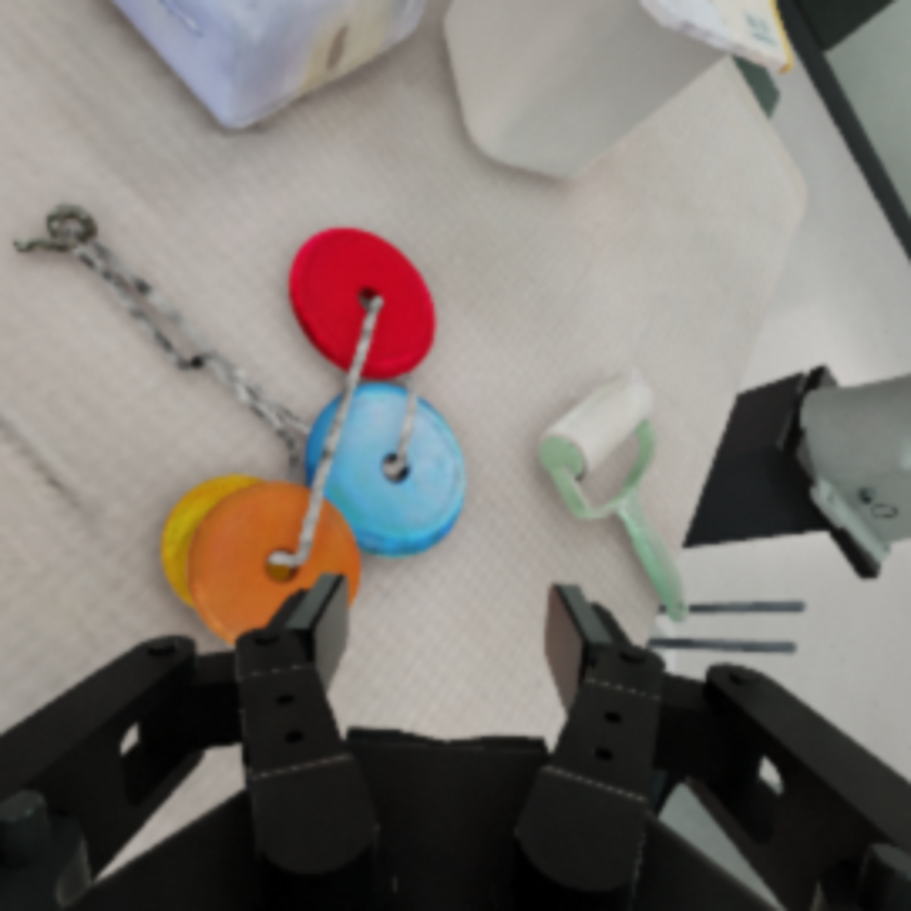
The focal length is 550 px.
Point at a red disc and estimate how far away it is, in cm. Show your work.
Position in the image: (337, 253)
Endpoints: (302, 243), (421, 362)
Apparent size = √((421 − 302)² + (362 − 243)²) = 168 px
Physical size ≈ 9.8 cm
Distance from the camera = focal length × physical size / apparent size = 550 × 9.8 / 168 = 32.1 cm
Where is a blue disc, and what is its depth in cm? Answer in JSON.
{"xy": [354, 465], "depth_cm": 32.2}
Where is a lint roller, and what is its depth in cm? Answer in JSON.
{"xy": [563, 452], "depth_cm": 39.0}
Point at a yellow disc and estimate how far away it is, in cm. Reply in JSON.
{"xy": [220, 485], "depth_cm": 28.0}
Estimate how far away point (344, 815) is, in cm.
5.8
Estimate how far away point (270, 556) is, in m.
0.277
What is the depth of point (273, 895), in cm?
5.3
